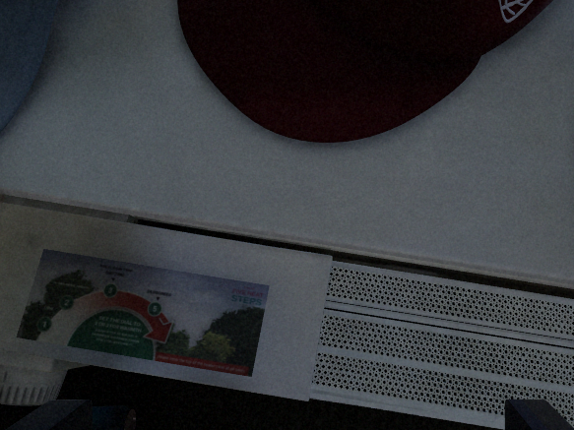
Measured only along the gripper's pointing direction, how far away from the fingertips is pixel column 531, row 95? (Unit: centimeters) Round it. About 18 centimeters.
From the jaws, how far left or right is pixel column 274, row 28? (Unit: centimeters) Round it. 3 centimeters to the left.
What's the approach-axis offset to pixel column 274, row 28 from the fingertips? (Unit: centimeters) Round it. About 16 centimeters.
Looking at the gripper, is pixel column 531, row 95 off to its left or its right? Right.
